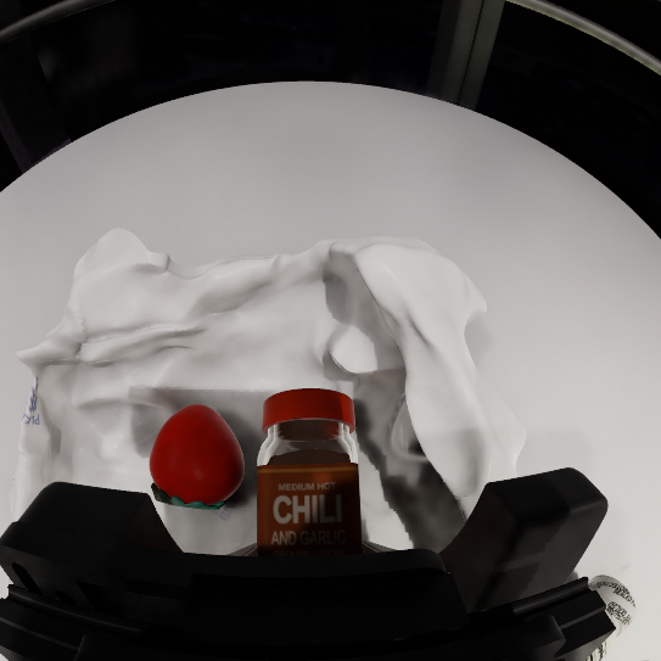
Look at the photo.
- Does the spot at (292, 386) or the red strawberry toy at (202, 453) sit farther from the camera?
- The spot at (292, 386) is the farther one.
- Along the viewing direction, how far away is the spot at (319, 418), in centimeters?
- Depth: 15.0 centimeters.
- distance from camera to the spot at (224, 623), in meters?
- It's 0.027 meters away.
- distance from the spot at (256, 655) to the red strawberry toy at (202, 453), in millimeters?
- I get 127 millimeters.
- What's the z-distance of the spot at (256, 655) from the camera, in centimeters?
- 2.6 centimeters or so.
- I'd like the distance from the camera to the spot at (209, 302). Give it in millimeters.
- Roughly 164 millimeters.
